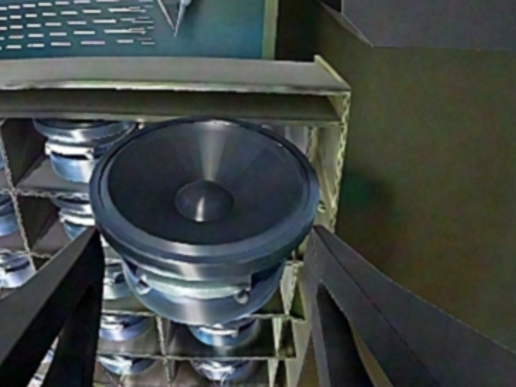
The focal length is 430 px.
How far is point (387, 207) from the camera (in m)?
1.147
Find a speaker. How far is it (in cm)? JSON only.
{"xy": [217, 262], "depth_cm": 8.6}
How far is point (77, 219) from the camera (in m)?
0.215
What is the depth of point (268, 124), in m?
0.183
